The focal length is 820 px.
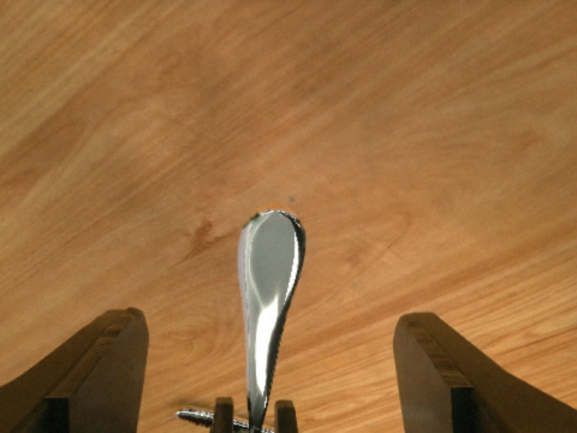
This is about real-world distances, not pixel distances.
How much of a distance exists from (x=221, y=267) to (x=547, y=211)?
0.114 meters

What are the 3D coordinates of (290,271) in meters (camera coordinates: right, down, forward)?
(0.000, 0.014, 0.210)

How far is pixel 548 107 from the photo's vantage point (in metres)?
0.235

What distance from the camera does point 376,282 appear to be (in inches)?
11.93

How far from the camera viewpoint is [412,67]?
0.737ft

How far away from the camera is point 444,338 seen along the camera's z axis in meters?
0.129

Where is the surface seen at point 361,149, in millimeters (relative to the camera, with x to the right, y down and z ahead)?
(22, -20, 249)

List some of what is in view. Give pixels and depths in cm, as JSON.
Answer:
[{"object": "silver fork", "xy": [269, 225], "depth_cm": 19.8}]

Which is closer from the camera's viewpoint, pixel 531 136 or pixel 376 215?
pixel 531 136

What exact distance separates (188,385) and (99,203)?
0.417 ft

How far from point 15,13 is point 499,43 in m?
0.127

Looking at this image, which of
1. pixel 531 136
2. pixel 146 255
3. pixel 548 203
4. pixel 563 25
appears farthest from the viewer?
pixel 146 255

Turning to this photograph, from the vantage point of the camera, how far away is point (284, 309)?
0.721 ft

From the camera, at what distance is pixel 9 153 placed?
0.253m

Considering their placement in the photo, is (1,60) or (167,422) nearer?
(1,60)

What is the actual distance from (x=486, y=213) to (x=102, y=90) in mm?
129

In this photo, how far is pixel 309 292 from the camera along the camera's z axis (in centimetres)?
30.9

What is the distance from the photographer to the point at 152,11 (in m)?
0.211
